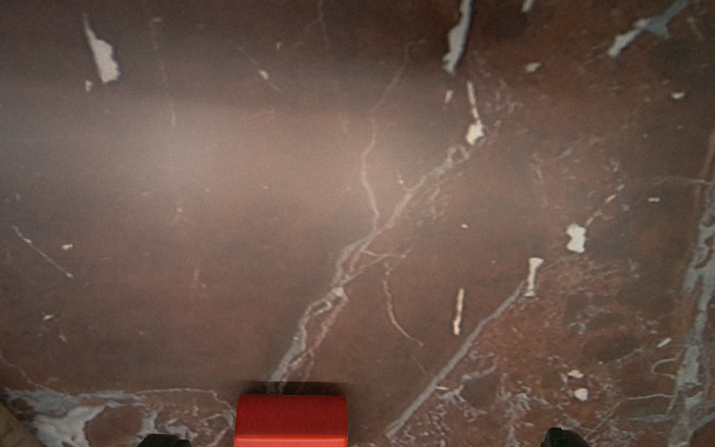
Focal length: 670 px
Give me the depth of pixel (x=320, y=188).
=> About 15.7 centimeters.
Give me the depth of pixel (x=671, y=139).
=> About 15.5 centimeters.
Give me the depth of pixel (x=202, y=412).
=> About 19.3 centimeters.
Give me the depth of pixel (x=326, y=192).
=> About 15.8 centimeters.
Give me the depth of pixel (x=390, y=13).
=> About 13.7 centimeters.
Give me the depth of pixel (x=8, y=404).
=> About 18.7 centimeters.
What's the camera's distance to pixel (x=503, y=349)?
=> About 18.6 centimeters.
